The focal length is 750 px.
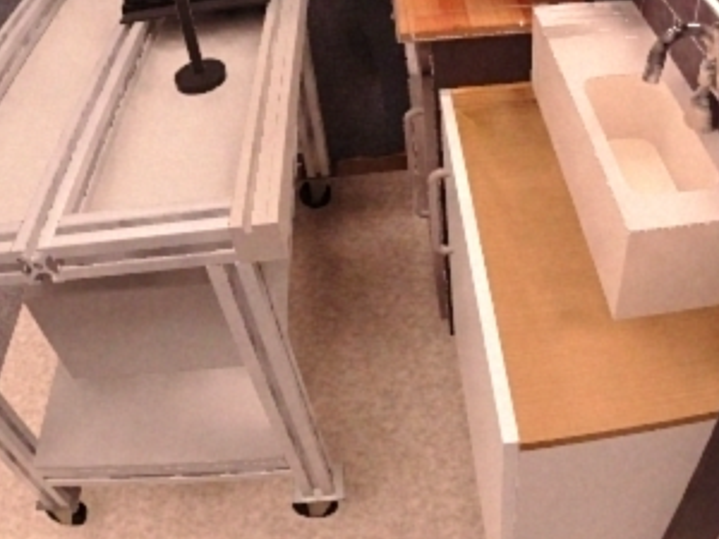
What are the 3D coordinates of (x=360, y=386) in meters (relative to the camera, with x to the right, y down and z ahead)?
(0.000, 0.173, 1.098)

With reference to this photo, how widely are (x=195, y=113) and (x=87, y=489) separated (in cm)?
59.7

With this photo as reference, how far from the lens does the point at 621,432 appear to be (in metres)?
0.51

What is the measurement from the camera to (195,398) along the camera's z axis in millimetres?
886

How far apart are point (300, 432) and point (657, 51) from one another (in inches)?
20.32

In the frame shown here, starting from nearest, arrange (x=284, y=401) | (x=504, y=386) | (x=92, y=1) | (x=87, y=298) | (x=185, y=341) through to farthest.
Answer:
(x=504, y=386) → (x=284, y=401) → (x=87, y=298) → (x=185, y=341) → (x=92, y=1)

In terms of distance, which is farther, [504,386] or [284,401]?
[284,401]

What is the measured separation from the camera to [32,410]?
3.719 ft

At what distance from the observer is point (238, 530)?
0.96 metres

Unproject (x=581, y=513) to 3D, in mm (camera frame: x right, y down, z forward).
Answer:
(186, 215, 606)

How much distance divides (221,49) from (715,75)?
562 millimetres

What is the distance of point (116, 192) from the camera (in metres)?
0.68

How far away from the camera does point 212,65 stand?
0.80 m

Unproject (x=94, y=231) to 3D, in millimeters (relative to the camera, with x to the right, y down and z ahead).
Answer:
(-223, -29, 602)

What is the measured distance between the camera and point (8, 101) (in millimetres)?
839

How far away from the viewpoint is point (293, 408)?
0.75 metres

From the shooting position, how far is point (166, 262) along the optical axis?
59.4 cm

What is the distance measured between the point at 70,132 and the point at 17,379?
0.65 meters

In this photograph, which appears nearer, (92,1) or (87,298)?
(87,298)

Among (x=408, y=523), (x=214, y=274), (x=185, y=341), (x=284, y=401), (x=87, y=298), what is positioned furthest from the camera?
(x=408, y=523)

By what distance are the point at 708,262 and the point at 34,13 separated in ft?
2.94

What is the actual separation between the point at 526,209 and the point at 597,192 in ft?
0.34

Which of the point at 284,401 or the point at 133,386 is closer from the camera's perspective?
the point at 284,401
